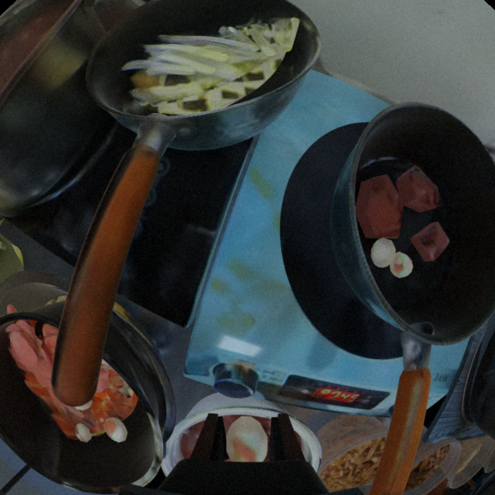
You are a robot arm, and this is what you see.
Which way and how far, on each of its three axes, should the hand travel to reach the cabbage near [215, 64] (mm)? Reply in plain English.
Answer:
30 mm to the left, 257 mm up and 84 mm forward in the hand's frame.
